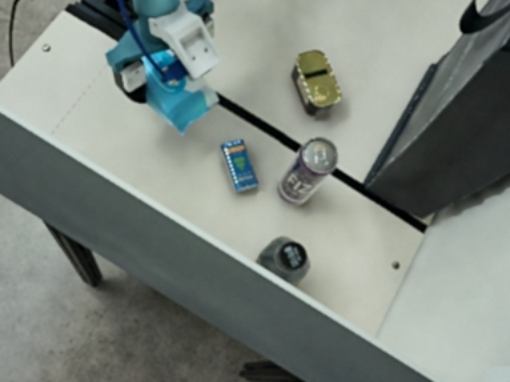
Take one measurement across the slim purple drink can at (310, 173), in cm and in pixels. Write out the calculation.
Actual size ≈ 5.3 cm
Edge pixels: (294, 158), (320, 183)
Apparent size = √((320 - 294)² + (183 - 158)²) = 36 px
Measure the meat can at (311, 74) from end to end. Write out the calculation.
Actual size ≈ 10.9 cm
Edge pixels: (302, 51), (327, 113)
Apparent size = √((327 - 302)² + (113 - 51)²) = 67 px
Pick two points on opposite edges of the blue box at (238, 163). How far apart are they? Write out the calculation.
Actual size ≈ 8.1 cm
Edge pixels: (231, 142), (247, 190)
Apparent size = √((247 - 231)² + (190 - 142)²) = 51 px
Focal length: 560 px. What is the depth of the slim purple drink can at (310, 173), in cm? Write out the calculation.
Distance = focal length × actual size / apparent size = 560 × 5.3 / 36 = 82.4 cm
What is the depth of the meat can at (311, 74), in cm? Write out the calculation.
Distance = focal length × actual size / apparent size = 560 × 10.9 / 67 = 91.1 cm
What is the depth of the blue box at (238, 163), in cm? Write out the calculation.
Distance = focal length × actual size / apparent size = 560 × 8.1 / 51 = 88.9 cm
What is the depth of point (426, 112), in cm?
82.0
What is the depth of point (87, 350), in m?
1.55
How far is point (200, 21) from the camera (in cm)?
68.1
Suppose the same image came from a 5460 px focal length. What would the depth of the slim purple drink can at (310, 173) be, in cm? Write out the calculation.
Distance = focal length × actual size / apparent size = 5460 × 5.3 / 36 = 803.8 cm
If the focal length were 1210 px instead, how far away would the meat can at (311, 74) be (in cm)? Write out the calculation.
Distance = focal length × actual size / apparent size = 1210 × 10.9 / 67 = 196.9 cm
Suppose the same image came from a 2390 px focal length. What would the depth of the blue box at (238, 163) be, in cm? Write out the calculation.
Distance = focal length × actual size / apparent size = 2390 × 8.1 / 51 = 379.6 cm
